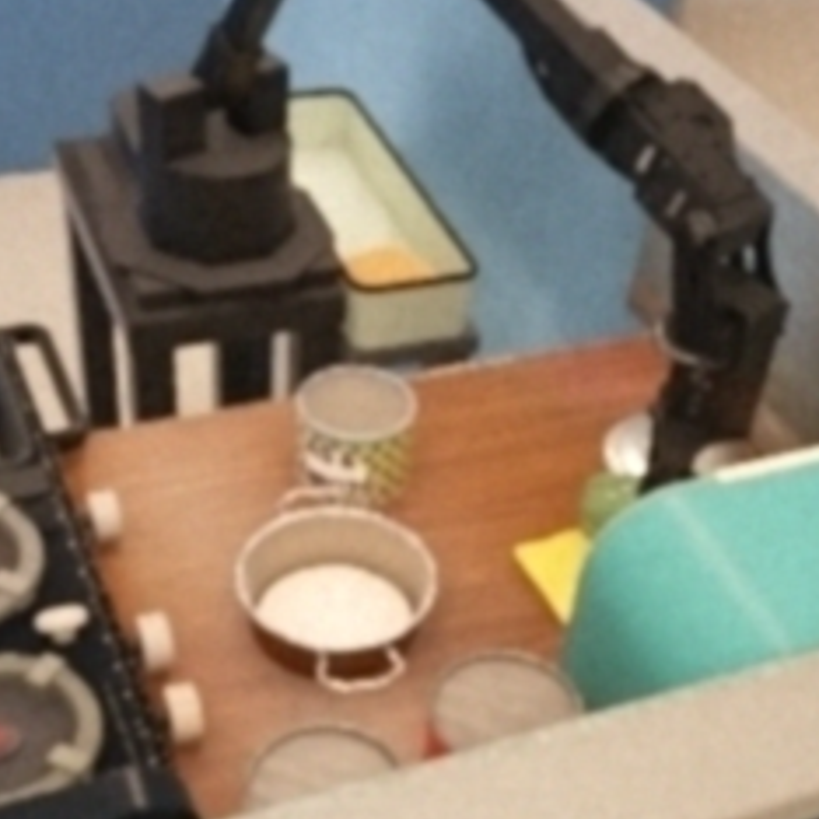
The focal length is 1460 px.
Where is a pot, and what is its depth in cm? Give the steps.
Location: (369, 596)
Opposite edges: (242, 549), (419, 629)
Apparent span = √((419 - 242)² + (629 - 549)²) = 194 px
Actual span ≈ 10.1 cm
Distance = focal length · actual span / apparent span = 1460 · 10.1 / 194 = 76.0 cm
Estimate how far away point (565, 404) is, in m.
0.911
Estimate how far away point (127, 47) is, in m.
2.302
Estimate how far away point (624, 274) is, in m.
1.009
